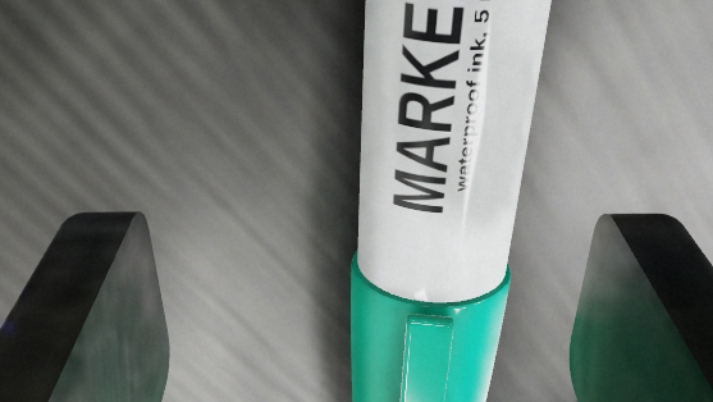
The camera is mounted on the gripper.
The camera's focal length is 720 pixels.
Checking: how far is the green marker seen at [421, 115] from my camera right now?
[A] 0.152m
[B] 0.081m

[B] 0.081m

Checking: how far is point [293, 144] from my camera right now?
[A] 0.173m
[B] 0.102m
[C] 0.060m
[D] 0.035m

[B] 0.102m

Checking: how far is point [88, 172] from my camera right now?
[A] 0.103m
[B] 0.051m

[A] 0.103m

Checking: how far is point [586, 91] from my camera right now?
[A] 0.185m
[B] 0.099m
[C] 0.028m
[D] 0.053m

[B] 0.099m

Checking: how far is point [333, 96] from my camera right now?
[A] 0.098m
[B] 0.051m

[A] 0.098m

